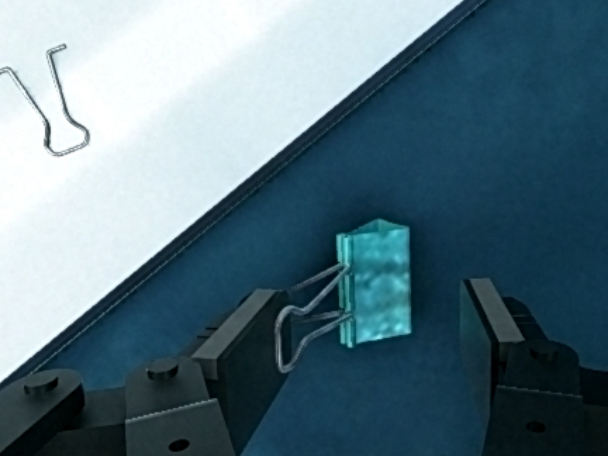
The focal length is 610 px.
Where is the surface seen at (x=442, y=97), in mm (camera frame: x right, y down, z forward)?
(41, -39, 171)

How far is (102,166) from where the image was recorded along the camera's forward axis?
181 mm

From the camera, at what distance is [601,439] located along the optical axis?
0.100 metres

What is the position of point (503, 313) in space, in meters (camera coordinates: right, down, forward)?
(0.042, 0.017, 0.126)

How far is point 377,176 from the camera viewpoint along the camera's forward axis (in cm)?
18.0

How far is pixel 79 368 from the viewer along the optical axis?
20.6cm

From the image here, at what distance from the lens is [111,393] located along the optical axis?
0.118 metres

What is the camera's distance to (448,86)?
0.558ft

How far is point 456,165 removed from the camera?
0.176 meters

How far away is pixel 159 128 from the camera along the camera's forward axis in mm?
176
